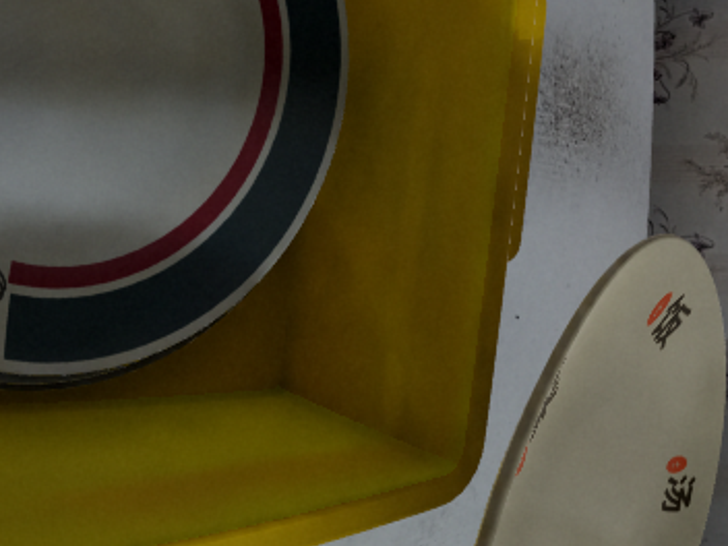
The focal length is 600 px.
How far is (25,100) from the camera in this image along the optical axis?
0.148m

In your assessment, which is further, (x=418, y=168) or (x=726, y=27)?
(x=726, y=27)

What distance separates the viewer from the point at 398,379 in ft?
0.642

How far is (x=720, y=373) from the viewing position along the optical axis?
172mm

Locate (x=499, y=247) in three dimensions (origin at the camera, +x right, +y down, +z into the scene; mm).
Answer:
(40, -8, 174)

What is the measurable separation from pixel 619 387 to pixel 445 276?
0.208 feet

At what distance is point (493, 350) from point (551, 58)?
0.250m

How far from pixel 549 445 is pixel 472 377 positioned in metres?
0.055

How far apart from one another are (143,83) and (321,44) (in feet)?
0.208

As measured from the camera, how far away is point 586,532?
5.46 inches

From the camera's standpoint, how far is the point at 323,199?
23.1 centimetres

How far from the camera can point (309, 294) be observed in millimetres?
234

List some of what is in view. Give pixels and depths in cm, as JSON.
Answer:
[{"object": "beige plate", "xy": [592, 542], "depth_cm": 14.2}]

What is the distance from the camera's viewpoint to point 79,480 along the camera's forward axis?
133mm

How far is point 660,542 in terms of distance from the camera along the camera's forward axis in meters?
0.172

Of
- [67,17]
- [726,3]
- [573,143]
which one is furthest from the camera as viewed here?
[726,3]

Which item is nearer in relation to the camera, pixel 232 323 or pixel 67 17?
pixel 67 17

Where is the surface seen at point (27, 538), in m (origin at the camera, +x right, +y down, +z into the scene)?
(-0.071, 0.052, 0.101)
